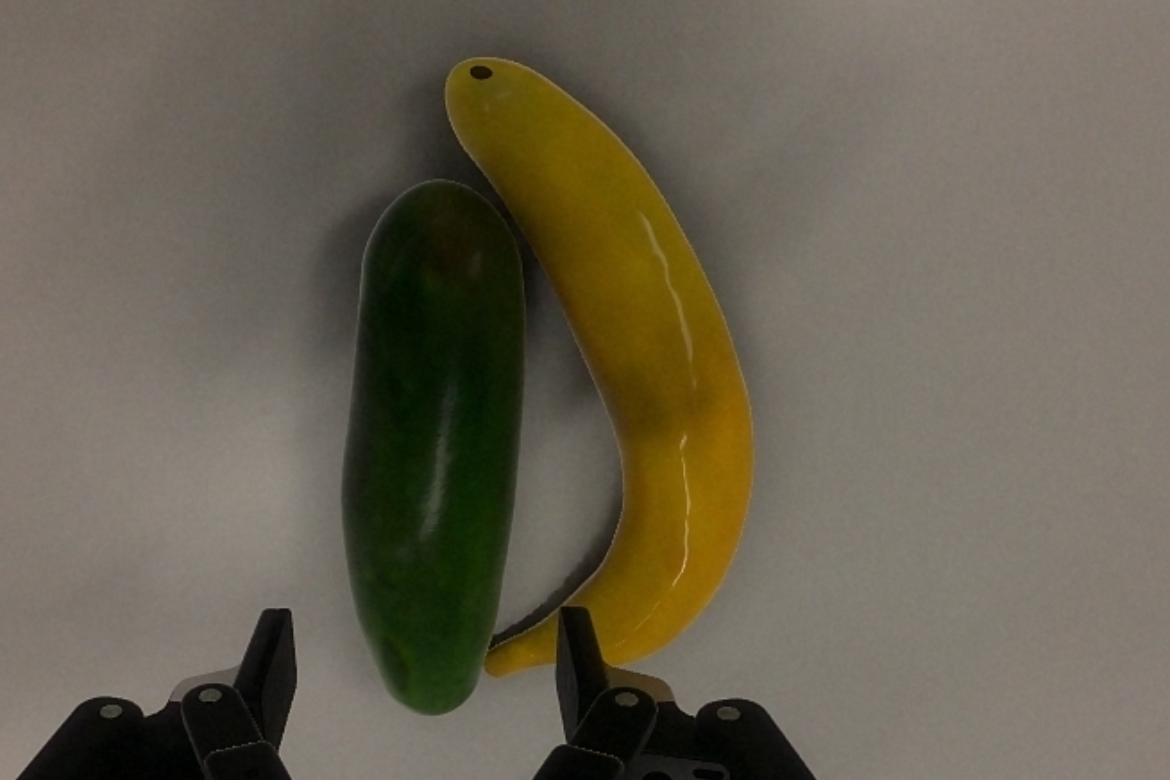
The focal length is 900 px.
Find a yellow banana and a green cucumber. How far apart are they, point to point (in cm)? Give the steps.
Yellow banana: pixel (627, 242), depth ≈ 20.5 cm
Green cucumber: pixel (469, 301), depth ≈ 20.8 cm
Offset in the image plane ≈ 3.9 cm
Depth offset = 20.8 - 20.5 = 0.3 cm
Straight-line distance = √(offset in the image plane² + depth offset²) = √(3.9² + 0.3²) = 3.9 cm
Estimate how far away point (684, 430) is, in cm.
22.2
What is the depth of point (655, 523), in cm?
24.0
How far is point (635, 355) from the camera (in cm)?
21.5
